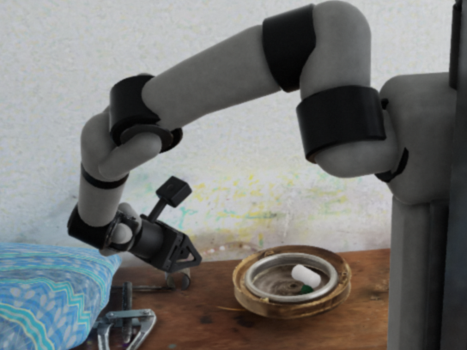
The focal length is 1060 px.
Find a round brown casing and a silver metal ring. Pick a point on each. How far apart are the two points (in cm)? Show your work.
Round brown casing: pixel (337, 300), depth ≈ 184.3 cm
Silver metal ring: pixel (328, 290), depth ≈ 185.3 cm
Offset across the image ≈ 2.4 cm
Depth offset = 185.3 - 184.3 = 1.0 cm
Distance = √(offset across the image² + depth offset²) = √(2.4² + 1.0²) = 2.6 cm
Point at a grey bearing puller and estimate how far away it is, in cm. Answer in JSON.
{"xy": [105, 328], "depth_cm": 181.5}
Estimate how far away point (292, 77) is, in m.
1.191
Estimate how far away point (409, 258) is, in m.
1.244
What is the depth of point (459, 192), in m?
1.122
